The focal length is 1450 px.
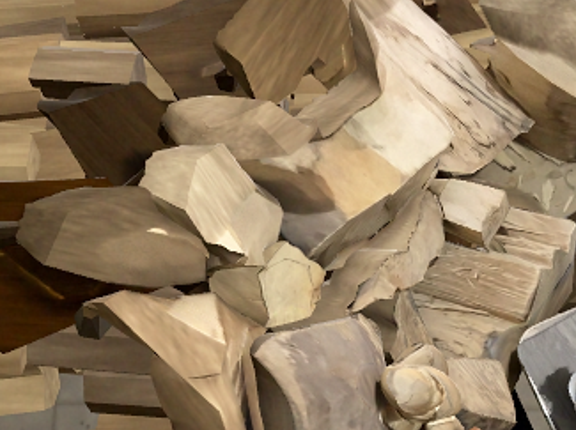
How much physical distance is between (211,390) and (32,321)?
0.356 metres

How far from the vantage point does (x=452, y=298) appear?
2.305m

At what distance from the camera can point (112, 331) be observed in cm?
222.8

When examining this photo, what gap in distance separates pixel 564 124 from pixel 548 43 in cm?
20.3

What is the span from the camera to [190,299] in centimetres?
202.9

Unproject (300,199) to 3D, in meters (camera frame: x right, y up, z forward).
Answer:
(0.018, 0.024, 2.174)

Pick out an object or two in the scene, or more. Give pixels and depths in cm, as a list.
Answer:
- pale wood block [197,179]: 207.4 cm
- wood wedge [190,360]: 198.4 cm

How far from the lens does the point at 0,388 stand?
2382 millimetres

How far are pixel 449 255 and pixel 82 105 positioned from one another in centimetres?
63.5

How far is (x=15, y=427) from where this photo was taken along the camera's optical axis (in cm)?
302.7

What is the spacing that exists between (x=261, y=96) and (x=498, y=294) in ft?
1.587

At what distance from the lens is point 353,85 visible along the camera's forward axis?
2384 mm

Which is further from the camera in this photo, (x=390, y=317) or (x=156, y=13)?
(x=156, y=13)

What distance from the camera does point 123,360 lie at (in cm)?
224.5

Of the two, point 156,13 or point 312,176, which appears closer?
point 312,176

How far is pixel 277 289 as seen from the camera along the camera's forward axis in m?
2.093

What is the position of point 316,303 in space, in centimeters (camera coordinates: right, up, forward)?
(4.2, -13.1, 214.3)
